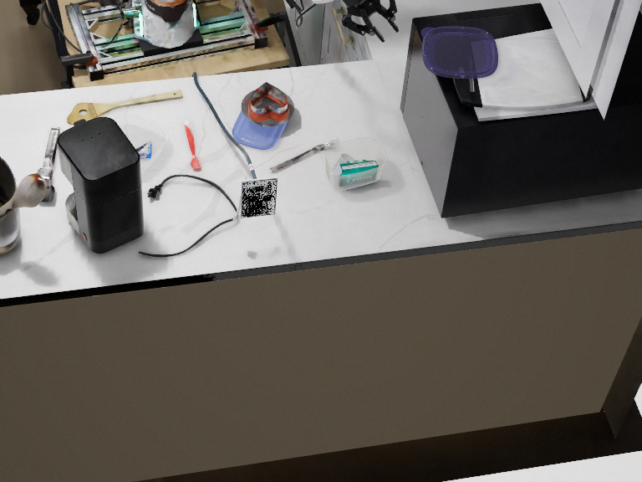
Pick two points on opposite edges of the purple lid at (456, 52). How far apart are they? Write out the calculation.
Actual span ~ 17.3 cm
Opposite edges: (422, 52), (498, 52)
Span in the image = 498 - 422 = 76 px
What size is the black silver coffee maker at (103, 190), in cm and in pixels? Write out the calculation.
Actual span ~ 30.7 cm
Opposite edges: (94, 118), (111, 250)
Span in the image = sqrt((111 - 94)**2 + (250 - 118)**2) = 133 px
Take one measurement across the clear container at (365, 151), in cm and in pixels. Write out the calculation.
Actual span ~ 11.6 cm
Opposite edges: (349, 139), (362, 185)
Span in the image = sqrt((362 - 349)**2 + (185 - 139)**2) = 48 px
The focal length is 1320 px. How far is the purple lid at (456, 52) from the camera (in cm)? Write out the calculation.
Distance = focal length * actual span / span in the image = 1320 * 17.3 / 76 = 300.5 cm
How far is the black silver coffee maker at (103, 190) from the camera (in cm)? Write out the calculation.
Distance = focal length * actual span / span in the image = 1320 * 30.7 / 133 = 304.7 cm
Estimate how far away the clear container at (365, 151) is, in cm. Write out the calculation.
Distance = focal length * actual span / span in the image = 1320 * 11.6 / 48 = 319.0 cm
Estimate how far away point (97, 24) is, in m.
3.75
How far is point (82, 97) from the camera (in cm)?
333.7
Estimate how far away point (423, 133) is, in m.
3.17
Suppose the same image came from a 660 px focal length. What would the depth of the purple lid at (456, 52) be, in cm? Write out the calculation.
Distance = focal length * actual span / span in the image = 660 * 17.3 / 76 = 150.2 cm
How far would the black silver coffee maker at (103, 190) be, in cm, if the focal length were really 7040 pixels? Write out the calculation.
Distance = focal length * actual span / span in the image = 7040 * 30.7 / 133 = 1625.0 cm
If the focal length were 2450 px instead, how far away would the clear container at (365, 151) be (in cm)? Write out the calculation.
Distance = focal length * actual span / span in the image = 2450 * 11.6 / 48 = 592.1 cm
